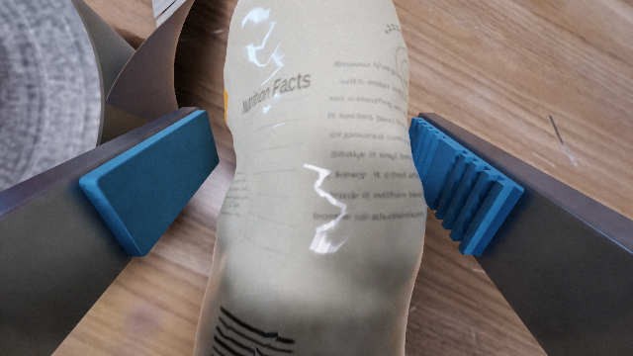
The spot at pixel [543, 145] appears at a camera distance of 13.9 cm.
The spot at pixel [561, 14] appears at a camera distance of 15.0 cm.
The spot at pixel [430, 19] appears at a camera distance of 13.5 cm.
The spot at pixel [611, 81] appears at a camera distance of 15.1 cm.
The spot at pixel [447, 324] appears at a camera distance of 12.0 cm.
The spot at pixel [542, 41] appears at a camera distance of 14.5 cm.
